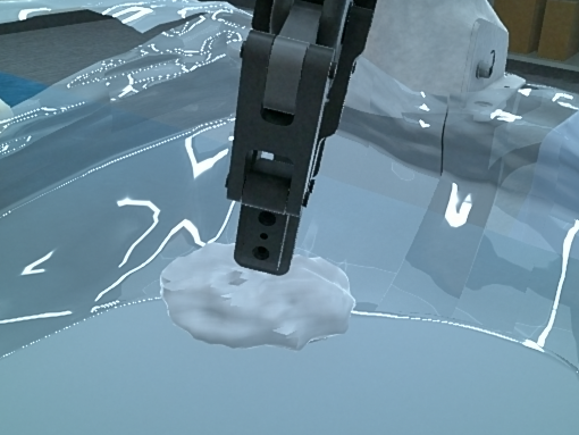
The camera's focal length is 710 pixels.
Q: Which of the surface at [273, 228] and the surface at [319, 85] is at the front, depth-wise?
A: surface at [319, 85]
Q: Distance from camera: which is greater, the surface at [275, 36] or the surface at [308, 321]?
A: surface at [308, 321]
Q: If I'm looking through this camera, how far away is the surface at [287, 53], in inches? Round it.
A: 8
